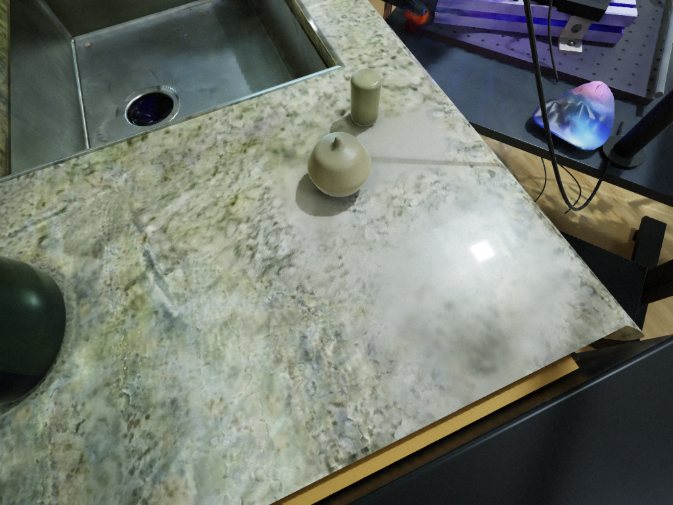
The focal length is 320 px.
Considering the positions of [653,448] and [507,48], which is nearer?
[653,448]

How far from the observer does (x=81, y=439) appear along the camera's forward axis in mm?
235

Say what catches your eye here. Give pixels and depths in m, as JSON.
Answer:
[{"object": "onion", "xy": [344, 174], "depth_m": 0.272}]

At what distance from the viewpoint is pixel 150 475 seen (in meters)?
0.224

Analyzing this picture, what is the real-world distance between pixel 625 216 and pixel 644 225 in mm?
110

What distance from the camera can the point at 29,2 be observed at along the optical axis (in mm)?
573

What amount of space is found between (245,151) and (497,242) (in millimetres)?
259

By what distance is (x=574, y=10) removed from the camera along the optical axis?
0.496 metres

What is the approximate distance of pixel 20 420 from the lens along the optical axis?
242 mm

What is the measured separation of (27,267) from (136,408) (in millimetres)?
146

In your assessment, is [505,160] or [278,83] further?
[505,160]

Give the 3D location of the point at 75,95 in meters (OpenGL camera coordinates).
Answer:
(-0.481, 0.290, -0.599)

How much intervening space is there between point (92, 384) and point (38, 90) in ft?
1.613

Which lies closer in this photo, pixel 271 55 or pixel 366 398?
pixel 366 398

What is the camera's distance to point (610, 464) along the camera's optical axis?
0.204 metres

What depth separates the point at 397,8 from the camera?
2.017 feet

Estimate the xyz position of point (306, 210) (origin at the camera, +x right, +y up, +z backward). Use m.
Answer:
(-0.028, 0.040, -0.305)

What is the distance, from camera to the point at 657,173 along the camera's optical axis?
437 millimetres
